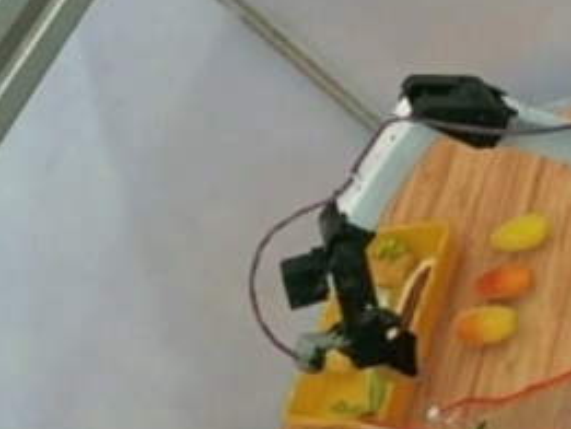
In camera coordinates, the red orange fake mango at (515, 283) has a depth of 5.0ft.
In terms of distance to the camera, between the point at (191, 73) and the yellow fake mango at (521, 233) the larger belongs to the point at (191, 73).
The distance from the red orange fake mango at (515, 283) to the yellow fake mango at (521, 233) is 0.3ft.
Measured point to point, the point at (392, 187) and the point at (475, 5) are 1.8ft apart.
